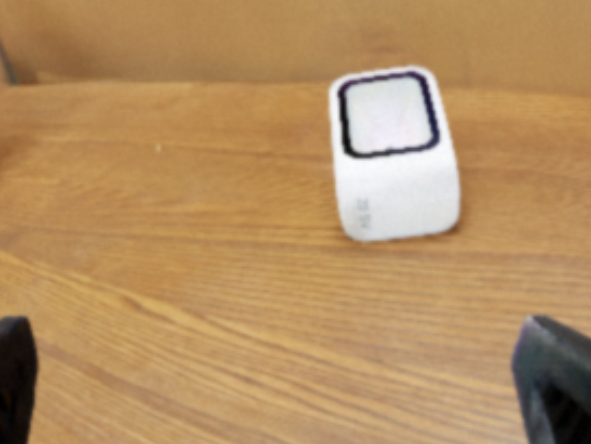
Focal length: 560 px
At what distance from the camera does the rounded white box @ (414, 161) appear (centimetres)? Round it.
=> About 40 cm from the camera.
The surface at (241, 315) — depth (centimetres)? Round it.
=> That's 39 cm.
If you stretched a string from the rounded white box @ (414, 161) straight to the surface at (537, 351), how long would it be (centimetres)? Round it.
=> About 31 cm, straight-line.
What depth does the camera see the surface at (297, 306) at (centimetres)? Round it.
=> Its depth is about 39 cm.
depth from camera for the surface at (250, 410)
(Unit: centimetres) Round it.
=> Roughly 33 cm from the viewpoint.
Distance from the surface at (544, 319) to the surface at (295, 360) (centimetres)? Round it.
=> 26 cm or so.
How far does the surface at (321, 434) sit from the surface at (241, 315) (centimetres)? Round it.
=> Close to 12 cm.
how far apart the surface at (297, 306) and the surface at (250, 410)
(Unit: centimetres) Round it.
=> 9 cm or so.
